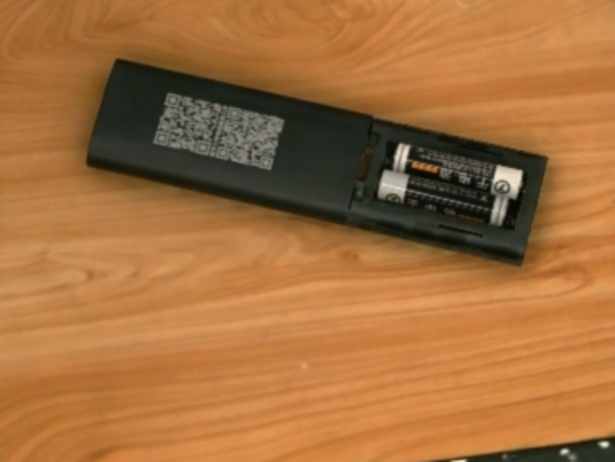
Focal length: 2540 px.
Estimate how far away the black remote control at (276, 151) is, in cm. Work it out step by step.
Real span ≈ 15.1 cm
Edge pixels: (98, 110), (535, 211)
Span in the image = √((535 − 98)² + (211 − 110)²) = 449 px
Depth = focal length × real span ÷ span in the image = 2540 × 15.1 ÷ 449 = 85.4 cm
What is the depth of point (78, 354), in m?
0.85
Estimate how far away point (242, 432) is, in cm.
83.8
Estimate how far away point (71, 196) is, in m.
0.87
